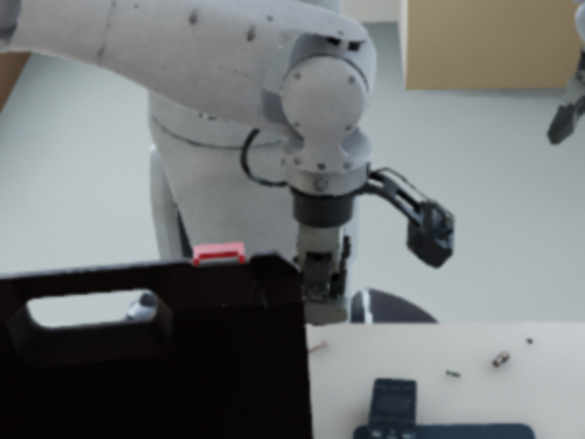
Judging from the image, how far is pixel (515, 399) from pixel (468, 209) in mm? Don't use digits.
one thousand nine hundred thirty-one millimetres

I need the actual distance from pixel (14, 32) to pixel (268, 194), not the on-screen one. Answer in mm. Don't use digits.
four hundred thirty-one millimetres

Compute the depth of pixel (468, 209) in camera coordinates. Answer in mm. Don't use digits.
three thousand one hundred ninety-one millimetres

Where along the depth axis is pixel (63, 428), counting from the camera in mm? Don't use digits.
nine hundred fifty-five millimetres

